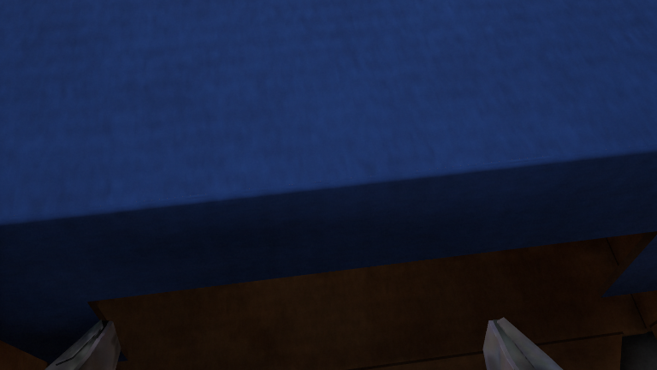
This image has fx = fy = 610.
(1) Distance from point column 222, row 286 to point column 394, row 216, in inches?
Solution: 4.9
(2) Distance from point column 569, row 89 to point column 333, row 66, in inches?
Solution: 1.9
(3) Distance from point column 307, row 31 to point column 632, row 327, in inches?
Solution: 6.7
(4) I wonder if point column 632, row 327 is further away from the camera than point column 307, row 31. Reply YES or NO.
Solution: YES
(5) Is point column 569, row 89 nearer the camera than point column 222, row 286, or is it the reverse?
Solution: point column 569, row 89
